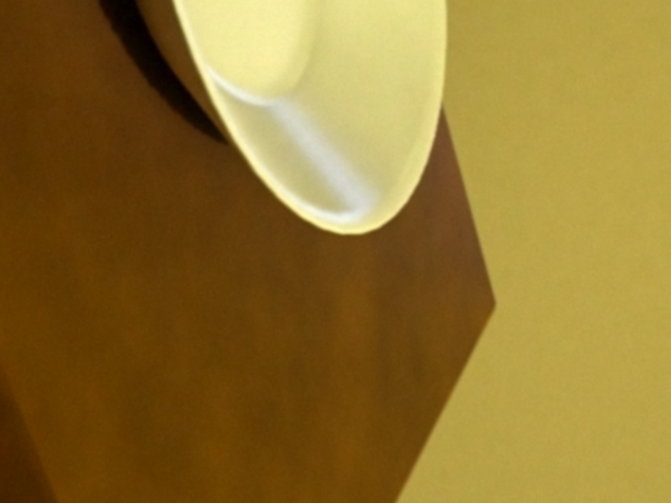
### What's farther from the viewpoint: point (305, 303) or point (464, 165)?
Point (464, 165).

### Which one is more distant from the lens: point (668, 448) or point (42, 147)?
Point (668, 448).

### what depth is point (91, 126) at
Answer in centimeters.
33.0 cm.

